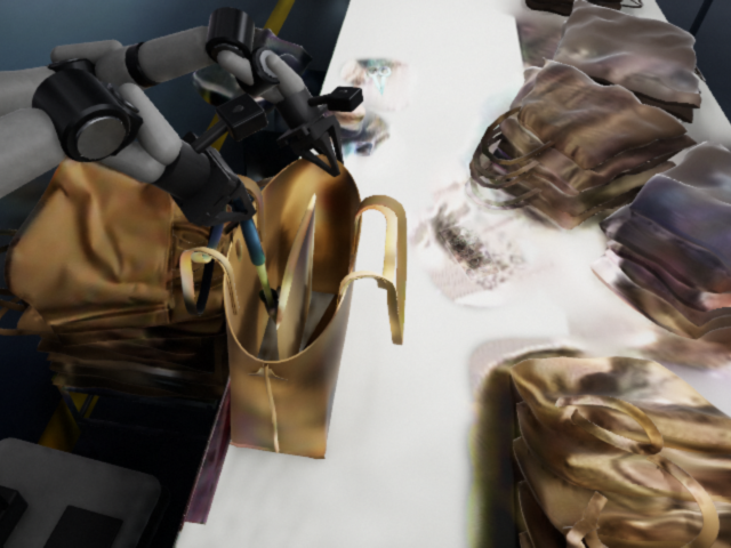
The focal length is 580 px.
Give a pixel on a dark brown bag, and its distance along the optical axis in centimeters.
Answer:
(601, 133), 131.3 centimeters

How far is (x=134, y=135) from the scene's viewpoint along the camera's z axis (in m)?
0.573

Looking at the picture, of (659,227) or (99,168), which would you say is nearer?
(659,227)

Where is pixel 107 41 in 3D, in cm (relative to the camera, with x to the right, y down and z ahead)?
(-39.8, -35.9, 89.0)

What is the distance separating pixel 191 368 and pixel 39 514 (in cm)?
60.1

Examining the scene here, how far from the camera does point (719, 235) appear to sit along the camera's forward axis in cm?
100.6

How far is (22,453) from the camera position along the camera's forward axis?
152.7 centimetres

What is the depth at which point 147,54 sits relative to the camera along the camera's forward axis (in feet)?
2.800

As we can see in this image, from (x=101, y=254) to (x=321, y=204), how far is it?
0.562m

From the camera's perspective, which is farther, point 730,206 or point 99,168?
point 99,168

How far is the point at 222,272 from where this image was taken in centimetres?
123.1

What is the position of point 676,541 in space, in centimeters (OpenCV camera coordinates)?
(38.1, 32.8, 72.3)

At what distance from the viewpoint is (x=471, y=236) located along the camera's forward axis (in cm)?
128.1

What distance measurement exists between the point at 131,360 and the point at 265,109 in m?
1.104

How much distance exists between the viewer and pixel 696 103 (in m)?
1.522

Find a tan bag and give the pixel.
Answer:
[302,240]

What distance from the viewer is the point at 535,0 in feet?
7.121

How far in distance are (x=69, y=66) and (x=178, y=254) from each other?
0.497 meters

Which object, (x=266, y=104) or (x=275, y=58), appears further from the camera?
(x=266, y=104)
